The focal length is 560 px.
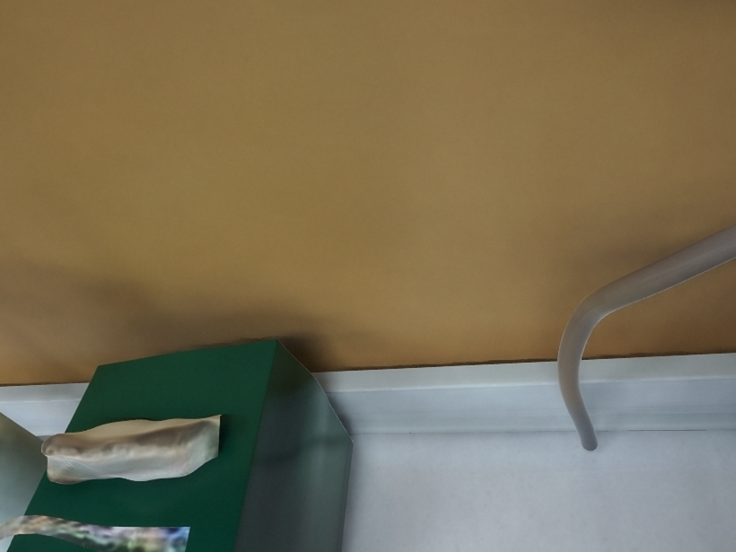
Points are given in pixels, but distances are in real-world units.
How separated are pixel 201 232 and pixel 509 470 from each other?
22.1cm

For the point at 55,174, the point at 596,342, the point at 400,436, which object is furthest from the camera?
the point at 400,436

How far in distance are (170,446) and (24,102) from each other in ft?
0.537

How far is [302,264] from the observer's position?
11.91 inches

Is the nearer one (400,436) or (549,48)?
(549,48)

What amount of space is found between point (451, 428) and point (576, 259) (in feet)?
0.475

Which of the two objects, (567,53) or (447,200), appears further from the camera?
(447,200)

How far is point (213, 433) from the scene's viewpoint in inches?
9.85

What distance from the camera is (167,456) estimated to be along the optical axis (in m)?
0.242

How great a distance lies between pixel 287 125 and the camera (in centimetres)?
24.0

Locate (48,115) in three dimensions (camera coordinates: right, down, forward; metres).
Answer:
(-0.142, -0.072, 0.257)

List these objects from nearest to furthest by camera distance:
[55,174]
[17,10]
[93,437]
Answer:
[17,10]
[93,437]
[55,174]

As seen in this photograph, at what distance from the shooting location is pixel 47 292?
36.0cm

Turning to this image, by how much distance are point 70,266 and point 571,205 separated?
28.0 centimetres

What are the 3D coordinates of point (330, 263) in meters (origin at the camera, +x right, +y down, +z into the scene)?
(-0.019, -0.007, 0.298)

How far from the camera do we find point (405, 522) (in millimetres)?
326

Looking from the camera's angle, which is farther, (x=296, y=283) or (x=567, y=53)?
(x=296, y=283)

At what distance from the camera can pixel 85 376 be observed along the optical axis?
1.427 ft

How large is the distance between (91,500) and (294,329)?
0.454 ft

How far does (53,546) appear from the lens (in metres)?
0.248

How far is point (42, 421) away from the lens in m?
0.460

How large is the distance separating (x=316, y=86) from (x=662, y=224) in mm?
161

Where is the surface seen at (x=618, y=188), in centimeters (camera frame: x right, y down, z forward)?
(10.6, -3.7, 23.6)
